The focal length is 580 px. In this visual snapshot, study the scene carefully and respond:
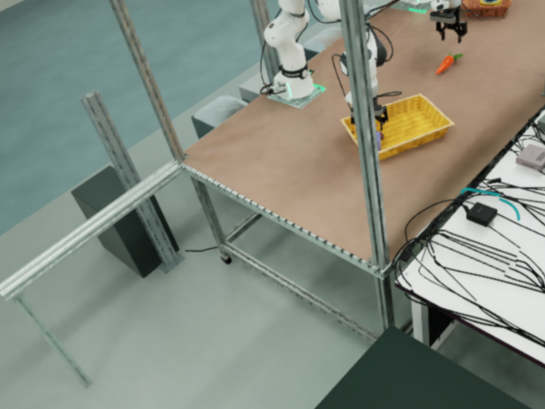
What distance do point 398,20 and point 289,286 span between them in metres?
1.603

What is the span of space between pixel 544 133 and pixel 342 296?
117.6 cm

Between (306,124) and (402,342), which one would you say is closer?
(402,342)

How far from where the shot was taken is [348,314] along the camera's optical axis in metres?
2.739

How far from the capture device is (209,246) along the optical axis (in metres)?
3.278

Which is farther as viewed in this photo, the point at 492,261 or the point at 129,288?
the point at 129,288

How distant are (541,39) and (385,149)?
112.3 centimetres

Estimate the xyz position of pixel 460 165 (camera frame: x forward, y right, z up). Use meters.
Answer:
(2.232, 0.729, 0.151)

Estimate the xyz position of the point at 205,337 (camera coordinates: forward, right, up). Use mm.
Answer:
(2818, -327, -645)

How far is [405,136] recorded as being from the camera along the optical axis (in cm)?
242.8

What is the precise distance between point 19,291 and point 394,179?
1521mm

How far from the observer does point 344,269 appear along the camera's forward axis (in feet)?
9.666

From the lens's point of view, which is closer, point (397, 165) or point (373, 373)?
point (373, 373)

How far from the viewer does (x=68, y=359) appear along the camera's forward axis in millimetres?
2613

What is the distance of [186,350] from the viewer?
2783 mm

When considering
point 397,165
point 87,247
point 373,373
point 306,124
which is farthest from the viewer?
point 87,247

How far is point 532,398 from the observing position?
225.2 cm

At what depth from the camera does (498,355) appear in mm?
2419

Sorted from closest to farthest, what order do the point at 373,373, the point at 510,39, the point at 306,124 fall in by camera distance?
the point at 373,373, the point at 306,124, the point at 510,39

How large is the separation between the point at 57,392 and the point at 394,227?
180.5 centimetres

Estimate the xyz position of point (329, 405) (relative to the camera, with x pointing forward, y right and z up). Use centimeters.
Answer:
(172.2, 17.2, -60.2)

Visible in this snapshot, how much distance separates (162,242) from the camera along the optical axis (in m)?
3.111

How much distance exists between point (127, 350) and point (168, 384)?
1.068 feet
